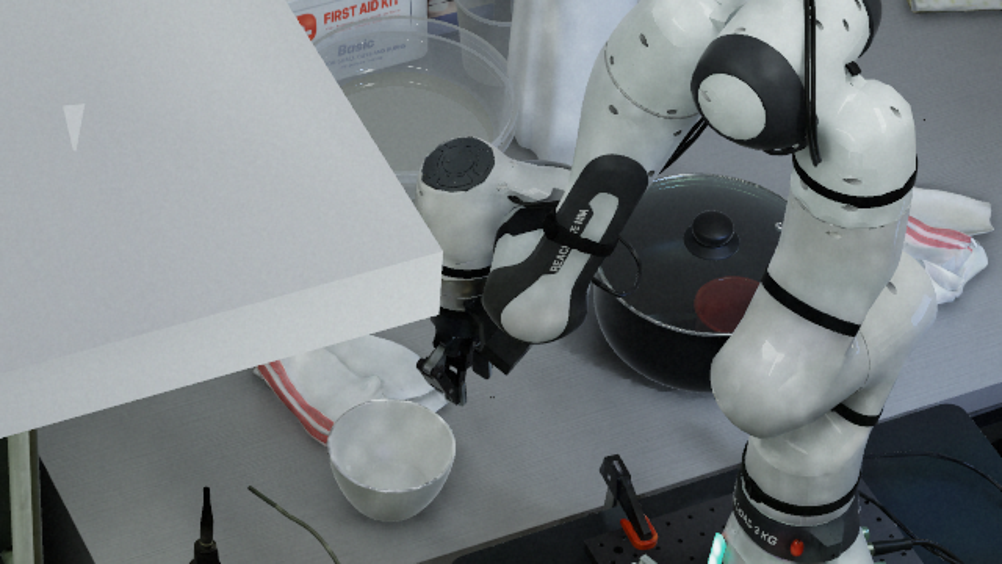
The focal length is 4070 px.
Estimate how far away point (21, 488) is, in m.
3.798
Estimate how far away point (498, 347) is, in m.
3.938
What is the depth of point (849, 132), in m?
3.572
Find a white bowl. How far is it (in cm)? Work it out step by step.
Location: (409, 455)
Edge pixels: (346, 410), (433, 497)
Span in pixels = √((433 - 346)² + (497 - 410)²) = 123 px
Real span ≈ 13.2 cm
Depth = focal length · real span / span in pixels = 4070 · 13.2 / 123 = 436.8 cm
